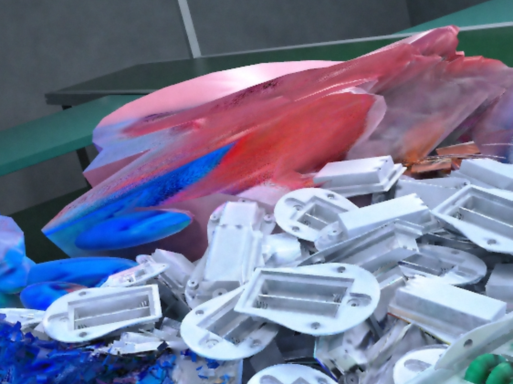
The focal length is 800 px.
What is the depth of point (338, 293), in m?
0.46
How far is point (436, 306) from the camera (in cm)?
44.8
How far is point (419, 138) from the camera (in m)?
0.64
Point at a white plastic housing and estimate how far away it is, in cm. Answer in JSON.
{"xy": [266, 296], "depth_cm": 47.3}
